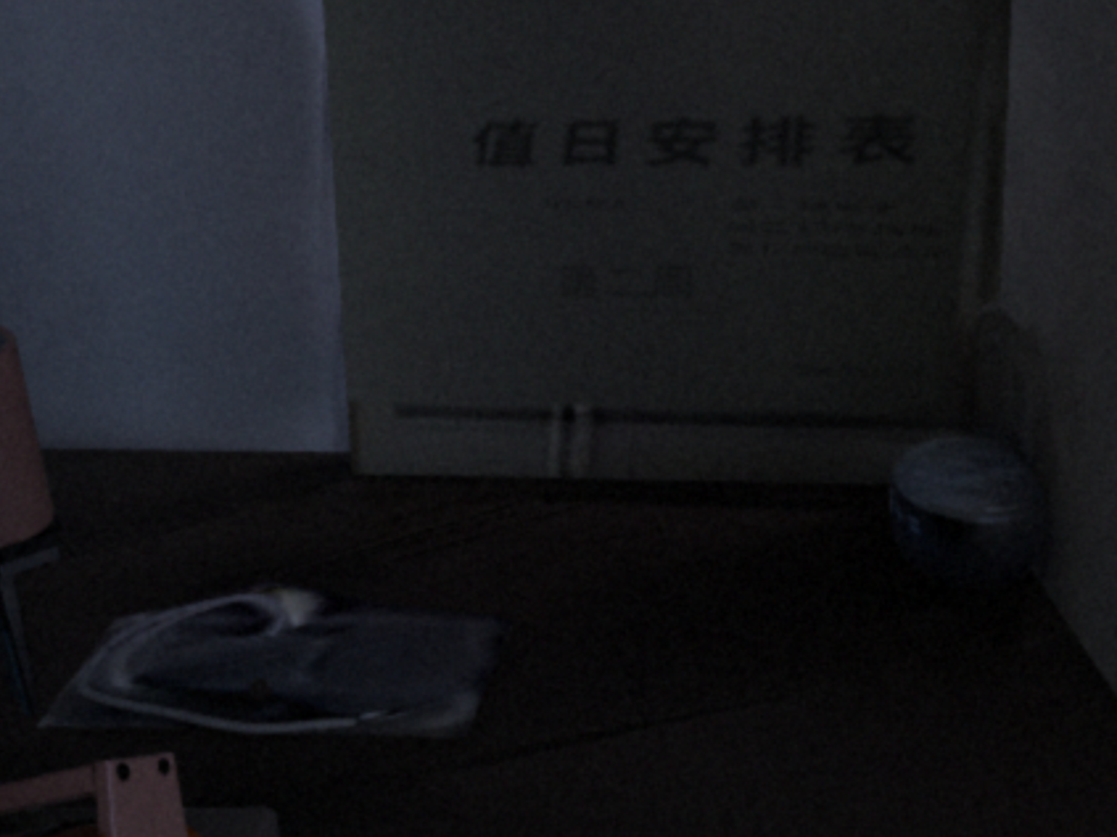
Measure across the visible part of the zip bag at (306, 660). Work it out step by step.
True span: about 20.6 cm
Edges: (92, 654), (493, 666)
Span in the image = sqrt((493 - 92)^2 + (666 - 654)^2) = 401 px
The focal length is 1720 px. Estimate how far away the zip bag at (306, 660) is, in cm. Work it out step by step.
Distance = focal length * true span / span in the image = 1720 * 20.6 / 401 = 88.4 cm
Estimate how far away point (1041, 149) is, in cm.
82.5
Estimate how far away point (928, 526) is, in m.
0.880
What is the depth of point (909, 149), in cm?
94.6
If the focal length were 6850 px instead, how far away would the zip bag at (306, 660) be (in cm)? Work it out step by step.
Distance = focal length * true span / span in the image = 6850 * 20.6 / 401 = 351.9 cm
